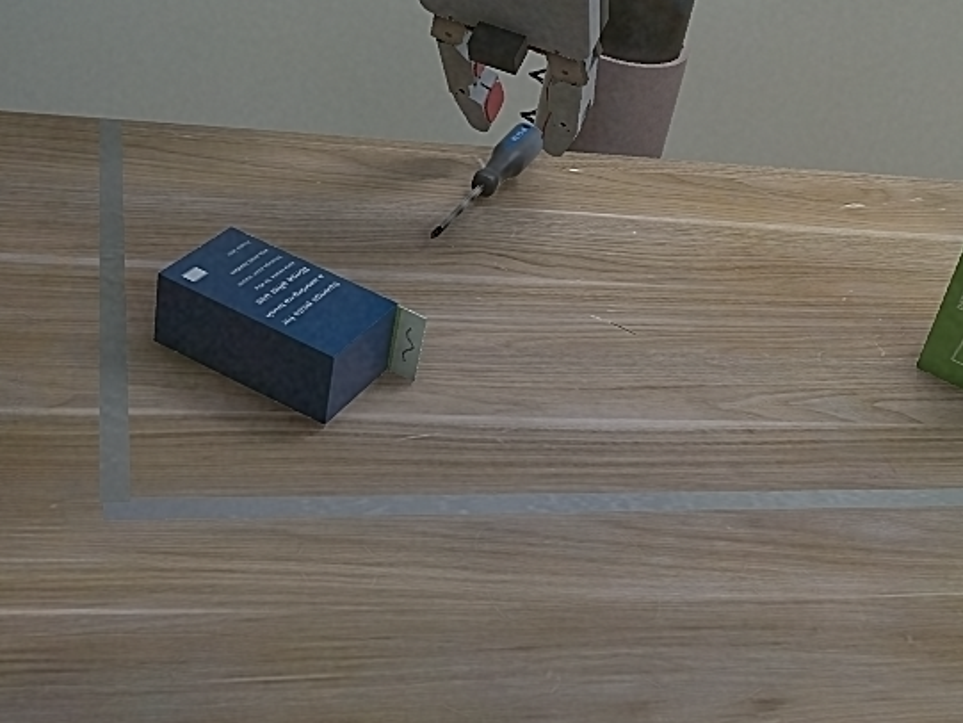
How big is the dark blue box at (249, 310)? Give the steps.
True size ≈ 16.4 cm
Edge pixels: (163, 270), (382, 373)
Size in the image = √((382 − 163)² + (373 − 270)²) = 242 px
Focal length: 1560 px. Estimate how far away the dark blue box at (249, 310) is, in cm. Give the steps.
Depth = focal length × true size / size in the image = 1560 × 16.4 / 242 = 105.7 cm
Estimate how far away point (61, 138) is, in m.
1.276
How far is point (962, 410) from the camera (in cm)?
121.4
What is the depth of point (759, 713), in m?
0.900
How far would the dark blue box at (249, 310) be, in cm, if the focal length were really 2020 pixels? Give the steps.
Depth = focal length × true size / size in the image = 2020 × 16.4 / 242 = 136.9 cm
